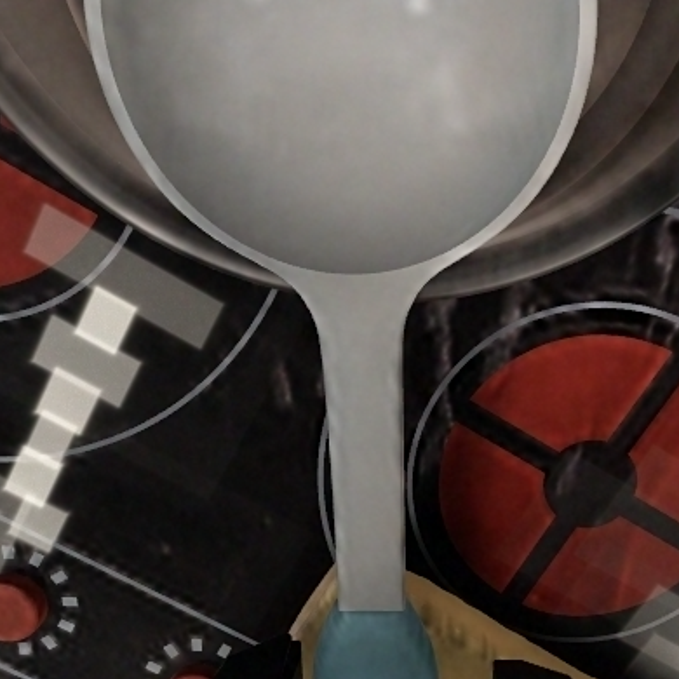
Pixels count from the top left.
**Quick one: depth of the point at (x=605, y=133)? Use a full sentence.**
The point at (x=605, y=133) appears at a camera distance of 84 mm.

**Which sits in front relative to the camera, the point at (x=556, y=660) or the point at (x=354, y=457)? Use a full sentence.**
Comparing the point at (x=556, y=660) and the point at (x=354, y=457), the smaller distance from the camera belongs to the point at (x=354, y=457).

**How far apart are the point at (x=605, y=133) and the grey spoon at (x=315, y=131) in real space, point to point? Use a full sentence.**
Measured in 3D, the distance from the point at (x=605, y=133) to the grey spoon at (x=315, y=131) is 45 mm.

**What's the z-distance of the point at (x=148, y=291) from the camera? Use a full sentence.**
The estimated depth of the point at (x=148, y=291) from the camera is 98 mm.

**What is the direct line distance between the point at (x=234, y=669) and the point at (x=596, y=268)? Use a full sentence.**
The point at (x=234, y=669) and the point at (x=596, y=268) are 79 mm apart.

